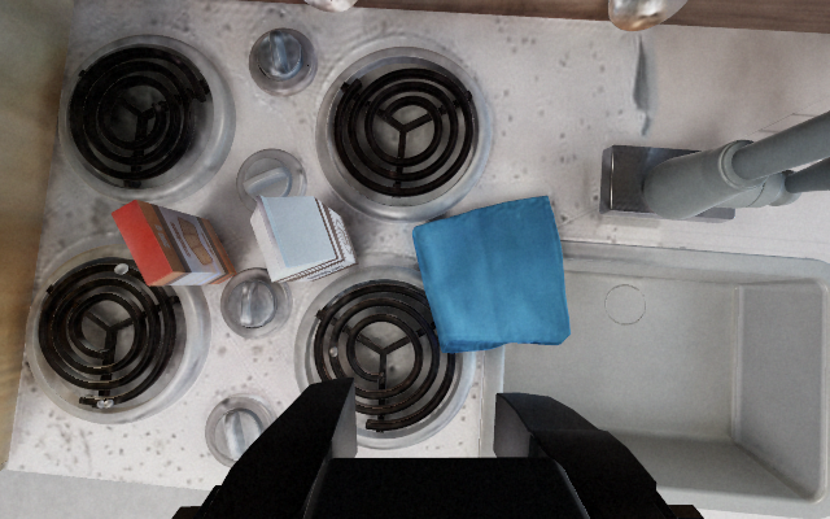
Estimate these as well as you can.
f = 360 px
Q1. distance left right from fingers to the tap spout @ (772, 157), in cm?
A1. Something like 17.2 centimeters right.

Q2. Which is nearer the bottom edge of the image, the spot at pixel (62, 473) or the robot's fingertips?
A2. The spot at pixel (62, 473) is nearer the bottom of the image than the robot's fingertips.

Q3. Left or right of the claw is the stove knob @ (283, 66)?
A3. It's left for the stove knob @ (283, 66).

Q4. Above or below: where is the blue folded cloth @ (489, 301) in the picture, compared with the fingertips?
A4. The blue folded cloth @ (489, 301) appears above the fingertips in the picture.

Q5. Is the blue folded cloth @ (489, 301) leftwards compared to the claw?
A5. No.

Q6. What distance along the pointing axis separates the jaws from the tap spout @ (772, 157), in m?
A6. Something like 0.087 meters.

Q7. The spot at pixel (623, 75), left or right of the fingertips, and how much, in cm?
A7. That's 15.8 centimeters right.

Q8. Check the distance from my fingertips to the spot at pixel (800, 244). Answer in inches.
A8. Approximately 13.1 inches.

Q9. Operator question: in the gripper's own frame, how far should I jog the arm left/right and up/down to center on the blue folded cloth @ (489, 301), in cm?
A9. The gripper should go 4.9 centimeters right and 1.2 centimeters down.

